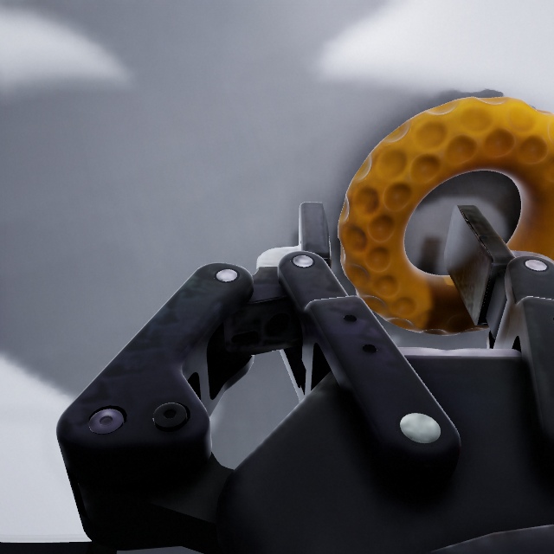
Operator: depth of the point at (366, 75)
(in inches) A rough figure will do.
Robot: about 7 inches
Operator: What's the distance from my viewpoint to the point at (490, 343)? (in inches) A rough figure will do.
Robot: about 5 inches
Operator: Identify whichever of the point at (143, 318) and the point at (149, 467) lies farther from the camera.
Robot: the point at (143, 318)
